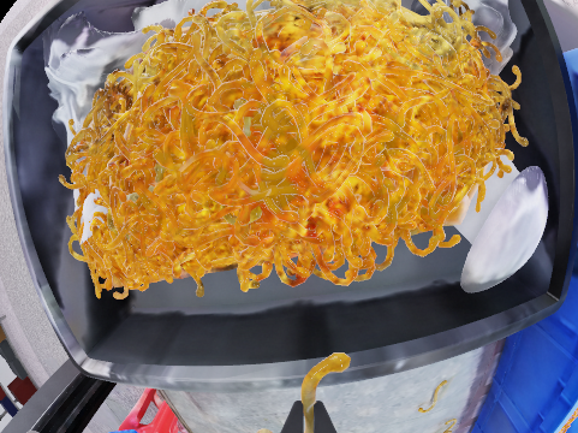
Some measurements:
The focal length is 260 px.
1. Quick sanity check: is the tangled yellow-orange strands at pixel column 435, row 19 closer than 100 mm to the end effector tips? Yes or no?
no
